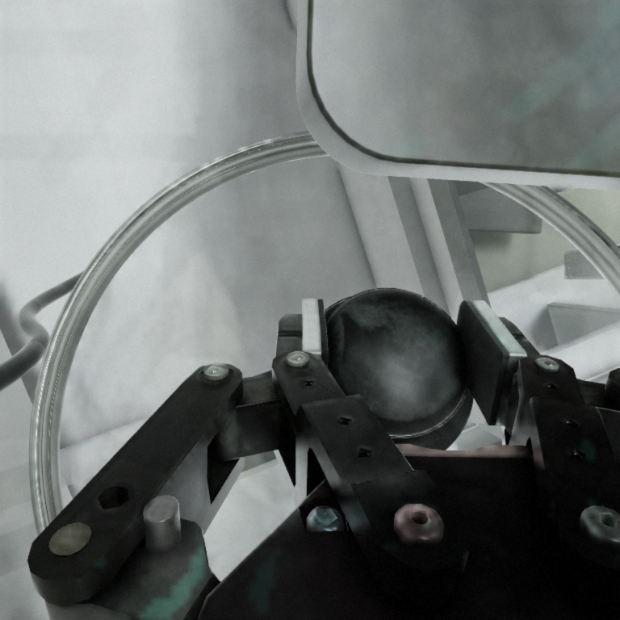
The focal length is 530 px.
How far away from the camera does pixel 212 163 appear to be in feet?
0.762

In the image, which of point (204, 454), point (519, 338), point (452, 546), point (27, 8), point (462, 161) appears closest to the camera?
point (452, 546)

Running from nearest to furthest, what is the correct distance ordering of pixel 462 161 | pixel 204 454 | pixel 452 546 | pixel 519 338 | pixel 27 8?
pixel 452 546
pixel 204 454
pixel 462 161
pixel 519 338
pixel 27 8

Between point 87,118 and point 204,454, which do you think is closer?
point 204,454

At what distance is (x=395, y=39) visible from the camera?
0.119 metres

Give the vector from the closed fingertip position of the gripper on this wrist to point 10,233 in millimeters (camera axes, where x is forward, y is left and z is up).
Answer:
(300, 289, 72)

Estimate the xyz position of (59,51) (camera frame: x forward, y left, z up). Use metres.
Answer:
(0.466, 0.219, 0.226)

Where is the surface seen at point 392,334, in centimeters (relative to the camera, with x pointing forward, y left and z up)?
(15.5, -2.4, -0.7)

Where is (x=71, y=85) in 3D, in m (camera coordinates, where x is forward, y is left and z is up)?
(0.470, 0.210, 0.197)

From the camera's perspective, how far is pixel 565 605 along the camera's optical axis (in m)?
0.070

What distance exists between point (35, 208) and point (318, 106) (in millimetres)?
433

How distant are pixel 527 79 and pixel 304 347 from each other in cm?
8.2

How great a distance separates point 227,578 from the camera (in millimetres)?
74

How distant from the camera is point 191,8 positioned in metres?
0.482

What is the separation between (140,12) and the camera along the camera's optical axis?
475 mm

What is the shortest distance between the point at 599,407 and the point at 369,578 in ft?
0.241

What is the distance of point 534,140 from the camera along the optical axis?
0.126m

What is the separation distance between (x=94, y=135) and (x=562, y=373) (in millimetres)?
466

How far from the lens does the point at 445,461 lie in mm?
95

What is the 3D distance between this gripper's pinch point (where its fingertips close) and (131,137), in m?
0.396

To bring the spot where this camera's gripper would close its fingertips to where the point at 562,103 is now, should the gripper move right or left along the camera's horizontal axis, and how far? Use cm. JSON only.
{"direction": "right", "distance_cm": 3.5}

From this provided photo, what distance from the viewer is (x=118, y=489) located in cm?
8.5

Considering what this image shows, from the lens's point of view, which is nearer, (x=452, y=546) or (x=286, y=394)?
(x=452, y=546)

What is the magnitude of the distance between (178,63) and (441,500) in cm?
49.9

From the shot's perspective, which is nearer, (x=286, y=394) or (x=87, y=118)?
(x=286, y=394)

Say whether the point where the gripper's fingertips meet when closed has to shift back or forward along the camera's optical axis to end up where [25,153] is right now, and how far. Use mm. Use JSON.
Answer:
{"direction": "forward", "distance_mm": 296}

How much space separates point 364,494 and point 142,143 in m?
0.473
